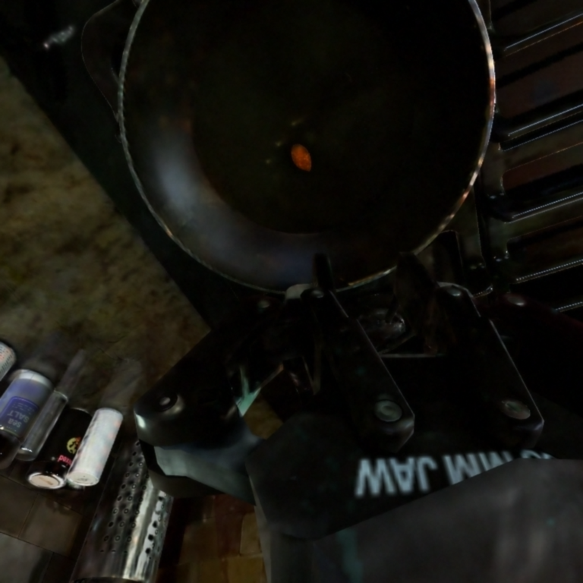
How far does the white shaker @ [92, 439] lie from the point of view of this shot (mm)? Reply in plain English.

The white shaker @ [92, 439] is at a depth of 474 mm.

Judging from the image, how far is the almond @ [300, 157] from the salt container @ [23, 392] (mm)? Reply in plain English.

The direct distance between the almond @ [300, 157] and the salt container @ [23, 392] works out to 440 mm.

Depth of the salt container @ [23, 392] from the viewer (mm)? Reply in plain English.

The image puts the salt container @ [23, 392] at a depth of 441 mm.

How far off is the spot at pixel [380, 124] from whoever took this picture (mm)? Reply in plain English.

Seen from the camera, the spot at pixel [380, 124] lies at a depth of 231 mm.

Quick one: depth of the almond @ [300, 157] (mm)? Reply in plain English.

The camera depth at the almond @ [300, 157] is 235 mm.

What distance separates the spot at pixel [30, 193] from the spot at pixel [416, 71] (mm)? Reply in plain English.

The spot at pixel [30, 193] and the spot at pixel [416, 71] sit about 320 mm from each other.

